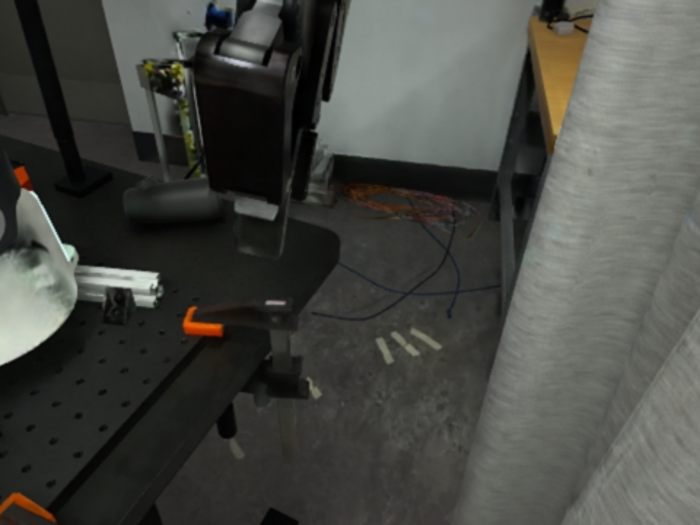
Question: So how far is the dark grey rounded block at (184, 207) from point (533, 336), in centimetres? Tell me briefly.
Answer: Straight-line distance, the dark grey rounded block at (184, 207) to point (533, 336): 44.9cm.

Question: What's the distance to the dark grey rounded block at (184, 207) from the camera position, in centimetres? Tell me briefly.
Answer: From the lens, the dark grey rounded block at (184, 207) is about 62.2cm away.

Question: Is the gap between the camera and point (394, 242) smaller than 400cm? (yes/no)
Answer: Yes

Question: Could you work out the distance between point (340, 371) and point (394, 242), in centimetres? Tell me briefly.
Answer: Between point (340, 371) and point (394, 242), the distance is 66.6cm.

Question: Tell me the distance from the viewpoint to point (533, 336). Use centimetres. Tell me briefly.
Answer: From the lens, point (533, 336) is about 66.8cm away.

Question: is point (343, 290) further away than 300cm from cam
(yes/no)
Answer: No

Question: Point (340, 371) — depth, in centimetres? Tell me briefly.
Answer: Measured from the camera, point (340, 371) is 156.3cm away.

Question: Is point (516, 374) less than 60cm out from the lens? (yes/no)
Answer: No

